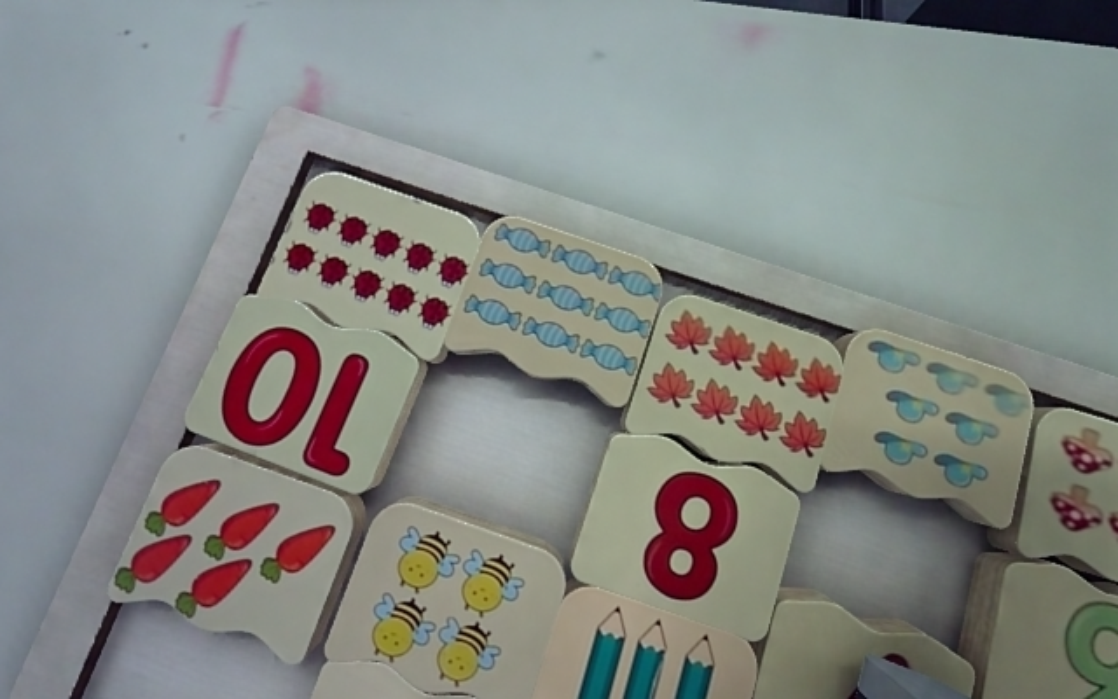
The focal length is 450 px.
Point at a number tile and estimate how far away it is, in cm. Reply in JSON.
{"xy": [722, 542], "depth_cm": 7.8}
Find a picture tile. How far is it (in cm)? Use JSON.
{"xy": [385, 264], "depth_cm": 8.3}
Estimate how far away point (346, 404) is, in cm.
8.0
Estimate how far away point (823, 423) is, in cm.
8.1
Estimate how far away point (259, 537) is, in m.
0.077
